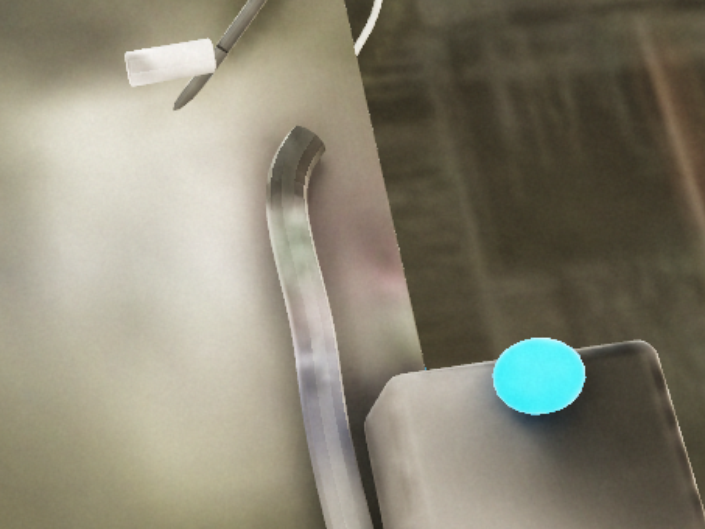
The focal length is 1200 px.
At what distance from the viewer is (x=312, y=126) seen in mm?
363

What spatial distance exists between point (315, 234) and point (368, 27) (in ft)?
3.017

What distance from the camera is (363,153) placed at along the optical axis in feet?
1.187

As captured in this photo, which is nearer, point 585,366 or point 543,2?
point 585,366

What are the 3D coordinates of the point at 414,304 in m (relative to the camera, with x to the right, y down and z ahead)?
(0.059, 0.037, 1.149)

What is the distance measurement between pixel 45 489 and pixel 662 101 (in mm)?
1051

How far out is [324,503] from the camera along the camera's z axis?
0.315 metres

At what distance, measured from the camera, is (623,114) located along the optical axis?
1.249 m

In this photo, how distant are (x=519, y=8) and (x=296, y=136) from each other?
3.213ft

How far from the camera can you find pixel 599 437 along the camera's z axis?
0.292 m

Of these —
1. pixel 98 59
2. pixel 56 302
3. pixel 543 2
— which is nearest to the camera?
pixel 56 302

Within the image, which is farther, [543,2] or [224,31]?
[543,2]

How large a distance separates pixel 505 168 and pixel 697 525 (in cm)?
93.8

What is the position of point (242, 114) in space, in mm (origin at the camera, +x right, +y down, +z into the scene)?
(-34, -46, 362)

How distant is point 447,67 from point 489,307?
0.856 feet

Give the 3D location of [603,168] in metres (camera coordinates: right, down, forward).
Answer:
(0.252, -0.097, 1.224)

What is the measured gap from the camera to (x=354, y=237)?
0.352 meters

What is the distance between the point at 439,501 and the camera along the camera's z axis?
28.2 cm

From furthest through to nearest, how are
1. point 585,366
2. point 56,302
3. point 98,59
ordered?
point 98,59 → point 56,302 → point 585,366

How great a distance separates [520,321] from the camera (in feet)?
3.793

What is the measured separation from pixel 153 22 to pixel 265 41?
3.6cm

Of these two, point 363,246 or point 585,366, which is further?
point 363,246

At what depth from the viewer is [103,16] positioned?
368mm
